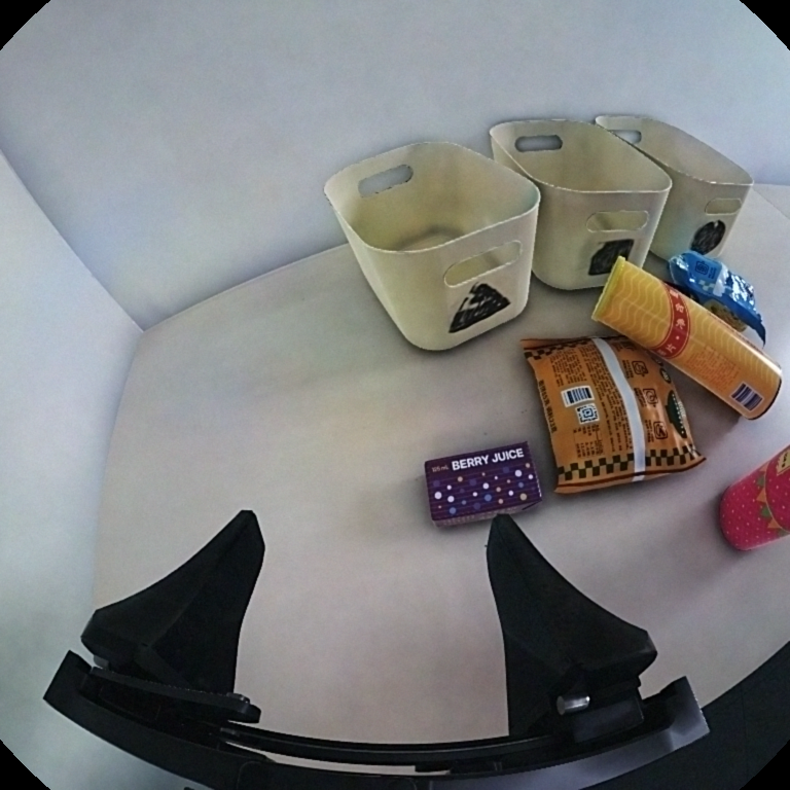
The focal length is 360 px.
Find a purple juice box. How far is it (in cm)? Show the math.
Position in the image: (450, 482)
Edge pixels: (427, 495), (536, 474)
Size in pixels = sqrt((536 - 427)^2 + (495 - 474)^2) = 111 px
True size: about 8.7 cm
Distance from the camera = focal length * true size / size in pixels = 360 * 8.7 / 111 = 28.2 cm
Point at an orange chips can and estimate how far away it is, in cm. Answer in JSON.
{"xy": [703, 331], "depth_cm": 23.5}
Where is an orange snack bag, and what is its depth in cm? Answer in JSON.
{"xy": [617, 442], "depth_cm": 25.4}
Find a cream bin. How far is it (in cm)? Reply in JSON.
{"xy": [410, 235], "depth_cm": 49.6}
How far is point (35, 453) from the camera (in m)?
0.294
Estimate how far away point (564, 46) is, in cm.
29.5
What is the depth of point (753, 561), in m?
0.185
